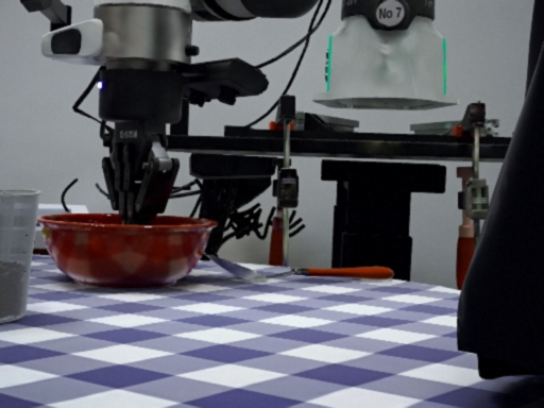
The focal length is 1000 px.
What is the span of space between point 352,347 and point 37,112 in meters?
1.660

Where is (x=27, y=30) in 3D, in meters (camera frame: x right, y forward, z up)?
(-0.526, 2.140, 0.373)

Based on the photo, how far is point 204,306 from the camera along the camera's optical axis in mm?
767

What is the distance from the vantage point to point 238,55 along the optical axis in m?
2.230

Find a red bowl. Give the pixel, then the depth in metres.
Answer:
(155,265), 0.840 metres

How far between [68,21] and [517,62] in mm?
1268

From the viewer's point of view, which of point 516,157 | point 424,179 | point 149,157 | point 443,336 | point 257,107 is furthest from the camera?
point 257,107

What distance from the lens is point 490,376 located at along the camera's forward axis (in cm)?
49.7

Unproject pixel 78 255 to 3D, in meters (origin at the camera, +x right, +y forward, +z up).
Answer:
(-0.163, 0.835, -0.043)

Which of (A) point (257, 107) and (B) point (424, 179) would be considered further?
(A) point (257, 107)

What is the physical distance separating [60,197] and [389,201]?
1163mm

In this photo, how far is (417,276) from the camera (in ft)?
7.664

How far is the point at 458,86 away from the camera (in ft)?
7.650

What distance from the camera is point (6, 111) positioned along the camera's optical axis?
7.023 feet

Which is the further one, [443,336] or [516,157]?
[443,336]

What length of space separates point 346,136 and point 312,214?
115.1 cm

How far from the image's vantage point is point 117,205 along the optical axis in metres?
0.923

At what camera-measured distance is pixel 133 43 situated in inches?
33.90
